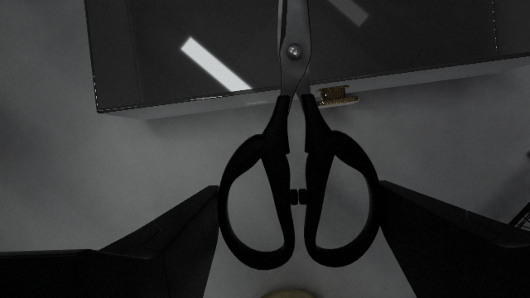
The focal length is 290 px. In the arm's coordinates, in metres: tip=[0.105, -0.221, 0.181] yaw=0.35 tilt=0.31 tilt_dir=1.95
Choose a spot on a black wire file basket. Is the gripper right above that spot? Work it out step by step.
Black wire file basket: at (522, 213)
Spot straight below the gripper: (276, 162)
Offset right in the picture ~ 0.187 m
Offset up in the picture ~ -0.041 m
Picture right, in the arm's axes = (cos(yaw), sin(yaw)) = (cos(0.35), sin(0.35)) = (0.939, 0.343)
Picture up, in the arm's axes = (-sin(yaw), cos(yaw)) = (-0.343, 0.939)
Move = offset right * picture right + offset up * picture up = 0.187 * (0.939, 0.343) + (-0.041) * (-0.343, 0.939) = (0.190, 0.026) m
New position = tip + move = (0.105, -0.221) + (0.190, 0.026) = (0.295, -0.195) m
Distance to move = sqrt(0.190**2 + 0.026**2) = 0.192 m
Lined up (within 0.02 m)? 0.192 >= 0.02, so no
